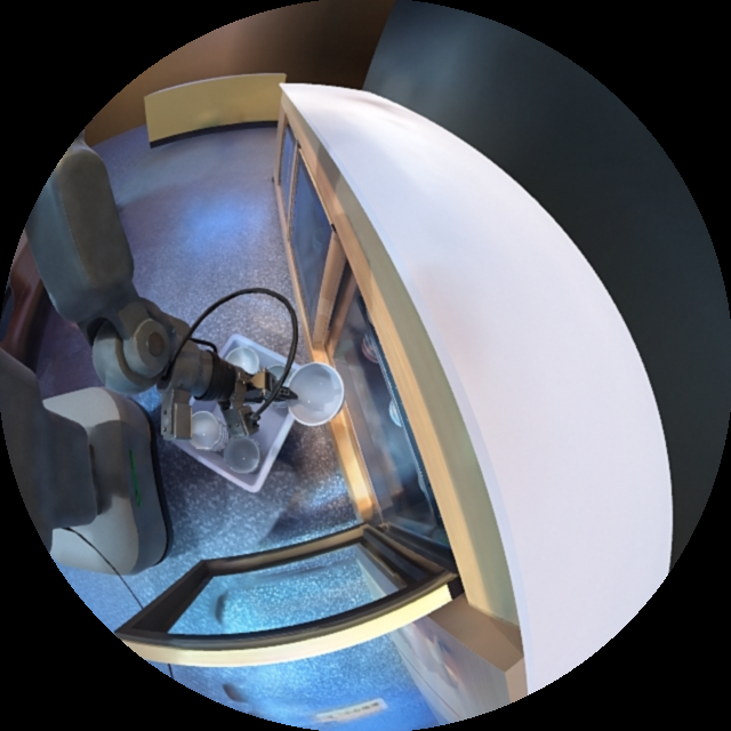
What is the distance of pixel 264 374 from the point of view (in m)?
0.343

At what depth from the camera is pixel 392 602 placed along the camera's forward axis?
19.4 centimetres

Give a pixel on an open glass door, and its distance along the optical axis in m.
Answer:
(355, 565), 0.385 m

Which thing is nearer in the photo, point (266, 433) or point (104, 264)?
point (104, 264)

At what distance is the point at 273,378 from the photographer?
0.377m

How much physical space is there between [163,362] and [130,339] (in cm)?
4.9

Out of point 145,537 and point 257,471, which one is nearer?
point 145,537

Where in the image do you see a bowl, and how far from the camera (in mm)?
(323, 392), 476 mm

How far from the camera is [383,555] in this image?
1.313 ft

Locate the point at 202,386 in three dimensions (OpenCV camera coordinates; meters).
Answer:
(-0.200, 0.026, 0.267)

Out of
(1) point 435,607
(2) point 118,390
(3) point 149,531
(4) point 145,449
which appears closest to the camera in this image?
(2) point 118,390

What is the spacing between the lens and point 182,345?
226 millimetres

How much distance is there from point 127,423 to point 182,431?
1.749 feet

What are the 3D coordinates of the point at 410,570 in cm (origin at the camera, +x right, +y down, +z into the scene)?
(6.7, 30.4, 28.6)

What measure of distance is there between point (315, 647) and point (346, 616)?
0.055m

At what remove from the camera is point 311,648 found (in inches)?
5.67

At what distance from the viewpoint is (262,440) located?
2.515 feet

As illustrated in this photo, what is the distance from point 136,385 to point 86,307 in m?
0.095

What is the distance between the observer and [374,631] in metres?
0.169
